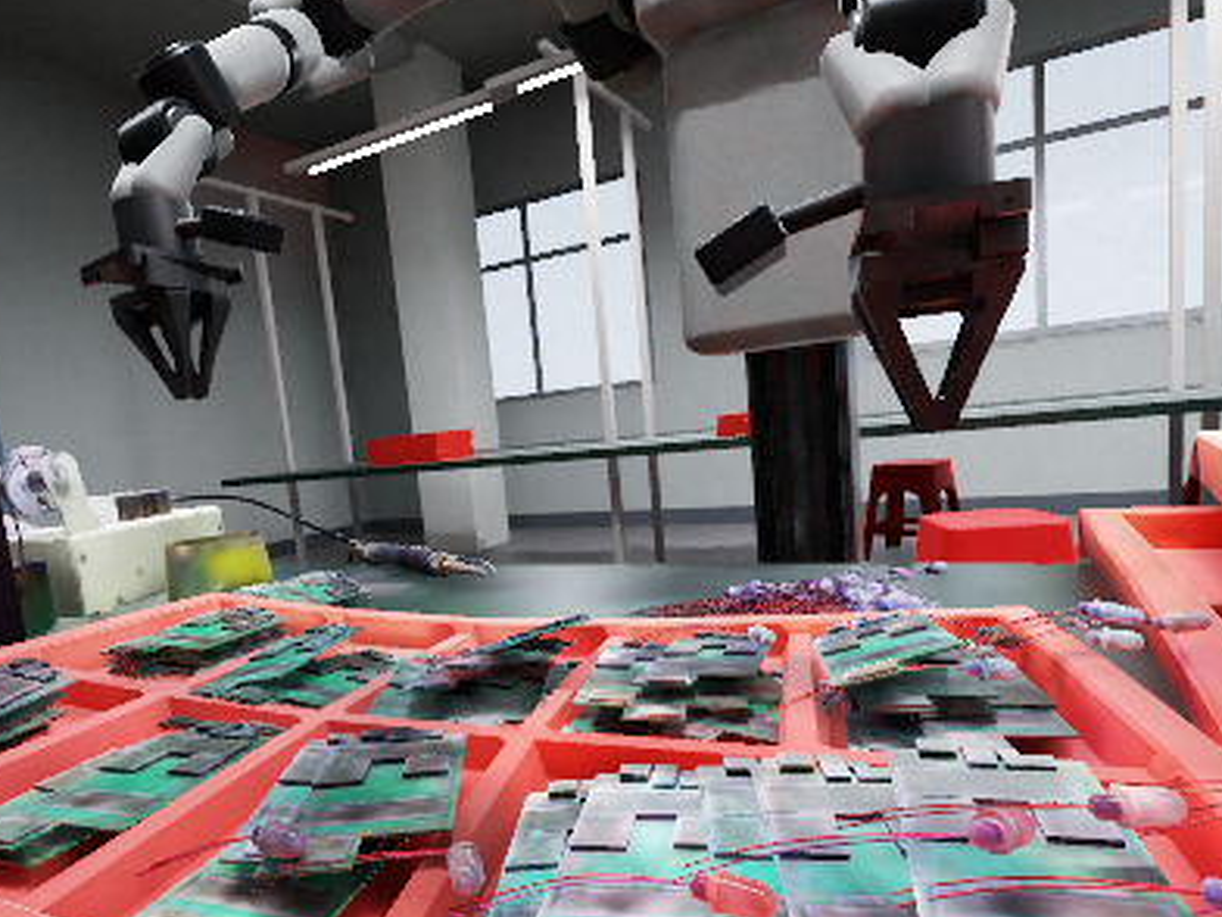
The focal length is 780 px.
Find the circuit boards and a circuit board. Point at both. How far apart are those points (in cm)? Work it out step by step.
Circuit boards: at (784, 828), depth ≈ 15.7 cm
Circuit board: at (163, 775), depth ≈ 22.1 cm
Gap in the image plane ≈ 15.3 cm
Depth gap = 22.1 − 15.7 = 6.4 cm
Total distance = √(gap in the image plane² + depth gap²) = √(15.3² + 6.4²) = 16.6 cm
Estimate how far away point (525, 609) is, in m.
0.487
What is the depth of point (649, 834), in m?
0.173
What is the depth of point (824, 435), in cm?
80.5
